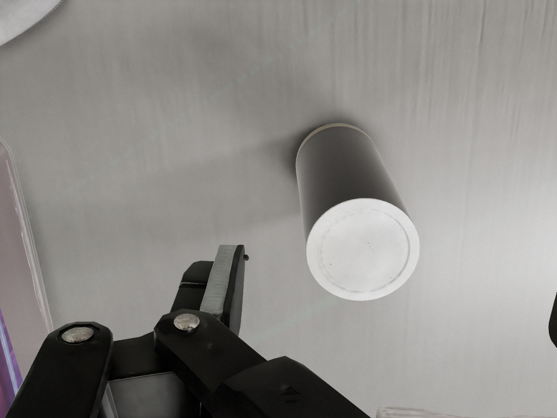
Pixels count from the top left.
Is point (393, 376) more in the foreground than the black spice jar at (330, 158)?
no
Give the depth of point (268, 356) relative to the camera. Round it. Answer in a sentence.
The distance between the lens and point (268, 356) is 33 cm.
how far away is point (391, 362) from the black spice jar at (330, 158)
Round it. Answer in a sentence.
Between the black spice jar at (330, 158) and point (391, 362), the distance is 16 cm.
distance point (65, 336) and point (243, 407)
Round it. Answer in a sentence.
The vector from point (65, 336) to point (243, 407) has a length of 4 cm.
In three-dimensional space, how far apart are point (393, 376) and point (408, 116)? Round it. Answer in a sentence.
Measured in 3D, the distance from point (393, 376) to point (408, 116) is 16 cm.
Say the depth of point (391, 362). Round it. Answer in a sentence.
Along the camera's viewing axis, point (391, 362) is 34 cm out.
